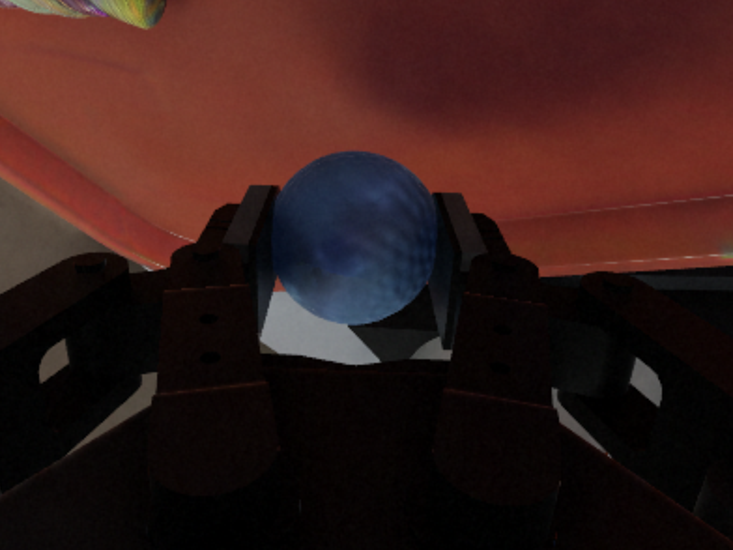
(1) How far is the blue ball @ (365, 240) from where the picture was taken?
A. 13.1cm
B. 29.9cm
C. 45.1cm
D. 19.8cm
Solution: A.
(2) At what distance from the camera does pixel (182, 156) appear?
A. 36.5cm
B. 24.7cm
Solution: B.
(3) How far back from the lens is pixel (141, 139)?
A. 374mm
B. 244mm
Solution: B.
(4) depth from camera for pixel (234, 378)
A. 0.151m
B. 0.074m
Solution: B.
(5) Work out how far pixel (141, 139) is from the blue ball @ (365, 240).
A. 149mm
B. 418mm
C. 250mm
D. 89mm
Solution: A.
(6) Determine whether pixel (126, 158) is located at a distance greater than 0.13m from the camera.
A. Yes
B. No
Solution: A.
